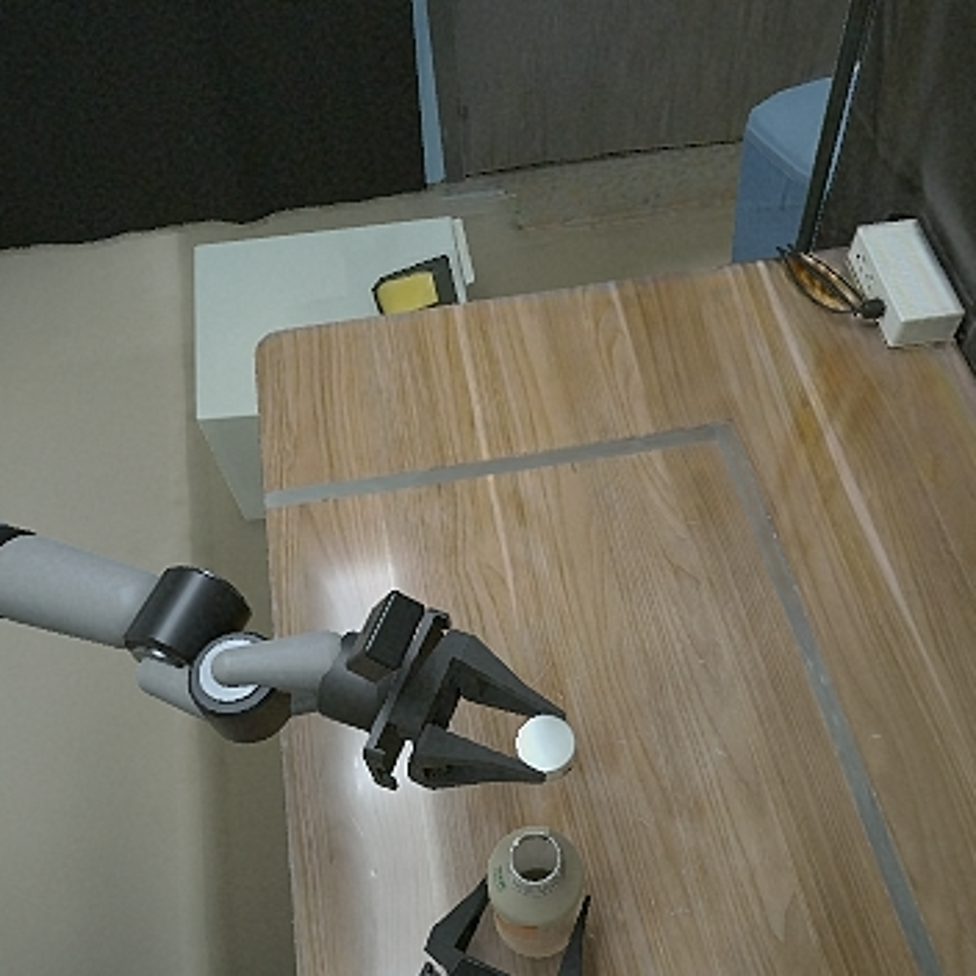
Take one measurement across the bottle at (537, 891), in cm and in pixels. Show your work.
True size: about 6.4 cm
Opposite edges: (488, 891), (585, 891)
Size in pixels = 585 - 488 = 97 px
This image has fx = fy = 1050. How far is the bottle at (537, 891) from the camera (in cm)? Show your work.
Distance from the camera = focal length * true size / size in pixels = 1050 * 6.4 / 97 = 69.3 cm
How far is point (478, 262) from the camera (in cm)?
237.7
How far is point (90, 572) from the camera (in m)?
0.692
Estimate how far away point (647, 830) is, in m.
0.848
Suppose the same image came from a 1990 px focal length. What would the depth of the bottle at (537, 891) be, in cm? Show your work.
Distance from the camera = focal length * true size / size in pixels = 1990 * 6.4 / 97 = 131.3 cm
